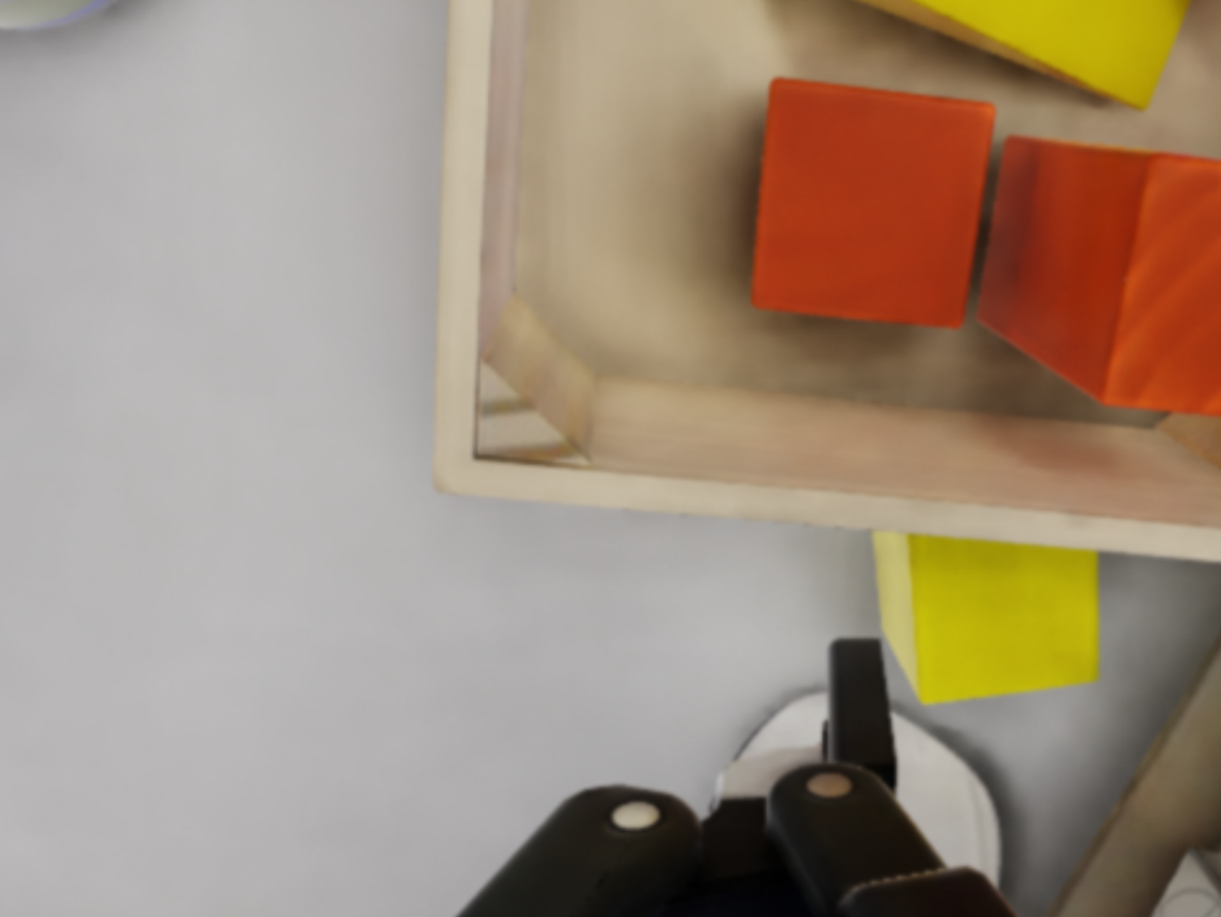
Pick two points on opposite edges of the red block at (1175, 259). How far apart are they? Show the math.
Physical size ≈ 2.9 cm
Edge pixels: (1155, 411), (1190, 156)
Size in the image = √((1190 − 1155)² + (411 − 156)²) = 257 px
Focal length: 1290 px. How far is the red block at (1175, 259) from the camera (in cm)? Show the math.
Depth = focal length × physical size ÷ size in the image = 1290 × 2.9 ÷ 257 = 14.6 cm
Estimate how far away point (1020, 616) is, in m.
0.20
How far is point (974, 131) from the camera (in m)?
0.17
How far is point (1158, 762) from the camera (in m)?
0.21
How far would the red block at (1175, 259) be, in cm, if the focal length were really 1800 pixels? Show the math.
Depth = focal length × physical size ÷ size in the image = 1800 × 2.9 ÷ 257 = 20.3 cm
